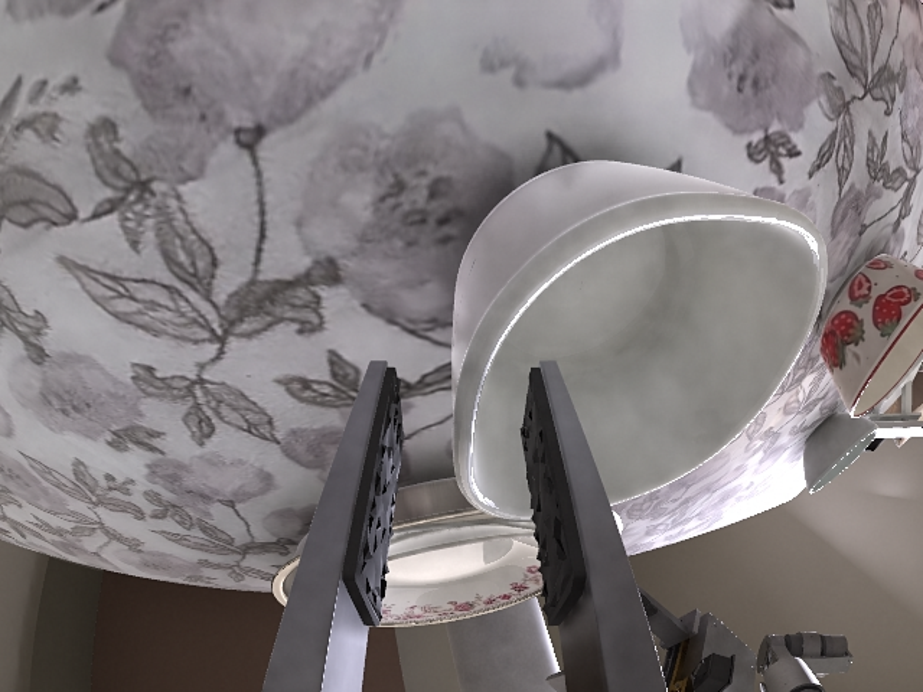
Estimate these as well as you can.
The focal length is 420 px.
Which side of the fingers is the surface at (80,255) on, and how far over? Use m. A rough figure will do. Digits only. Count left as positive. 0.13
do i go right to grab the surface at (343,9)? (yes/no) No
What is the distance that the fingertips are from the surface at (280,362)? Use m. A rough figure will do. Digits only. 0.08
